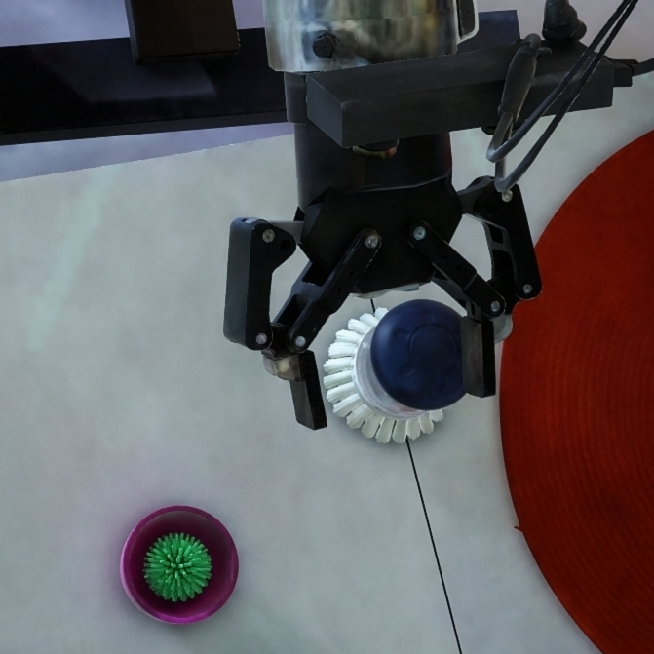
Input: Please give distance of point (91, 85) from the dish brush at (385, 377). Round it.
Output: 0.8 metres
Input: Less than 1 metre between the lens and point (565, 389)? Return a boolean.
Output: false
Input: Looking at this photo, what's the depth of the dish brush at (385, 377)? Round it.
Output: 1.3 metres
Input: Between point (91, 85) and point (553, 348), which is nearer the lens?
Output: point (553, 348)
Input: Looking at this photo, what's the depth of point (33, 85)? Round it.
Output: 2.0 metres
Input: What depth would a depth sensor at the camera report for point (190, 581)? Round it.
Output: 1.3 metres
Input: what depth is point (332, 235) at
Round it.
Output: 1.2 metres
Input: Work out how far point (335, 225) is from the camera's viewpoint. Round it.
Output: 1.2 metres
